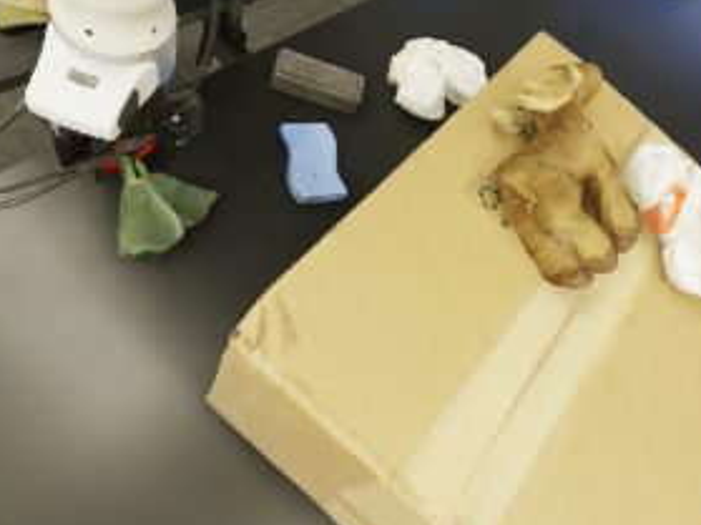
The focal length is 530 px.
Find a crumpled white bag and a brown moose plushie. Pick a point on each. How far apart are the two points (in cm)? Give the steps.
Crumpled white bag: pixel (687, 204), depth ~ 46.2 cm
Brown moose plushie: pixel (571, 187), depth ~ 41.7 cm
Gap across the image ~ 11.7 cm
Depth gap = 46.2 - 41.7 = 4.5 cm
Straight-line distance = sqrt(gap across the image**2 + depth gap**2) = sqrt(11.7**2 + 4.5**2) = 12.5 cm
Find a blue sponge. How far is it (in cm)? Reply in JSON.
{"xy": [302, 169], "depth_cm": 68.6}
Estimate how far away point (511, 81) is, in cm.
51.5
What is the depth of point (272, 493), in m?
0.541
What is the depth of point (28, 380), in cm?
50.9
